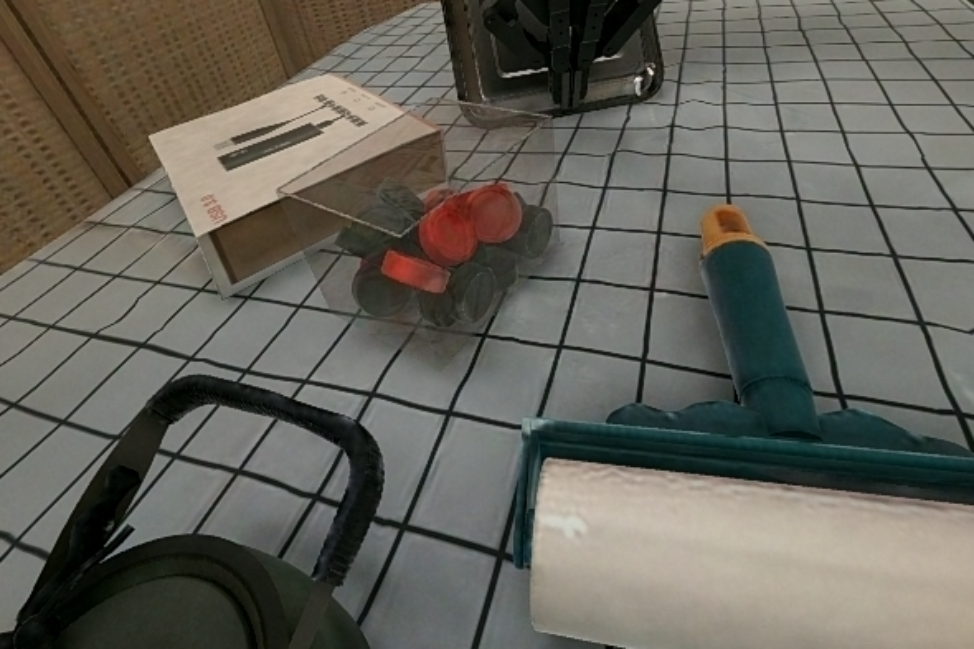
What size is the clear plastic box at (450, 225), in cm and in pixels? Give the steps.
Physical size ≈ 13.9 cm
Endpoints: (325, 299), (556, 163)
Apparent size = √((556 - 325)² + (299 - 163)²) = 268 px
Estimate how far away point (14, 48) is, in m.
0.61
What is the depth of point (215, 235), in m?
0.28
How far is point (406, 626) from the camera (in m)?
0.16
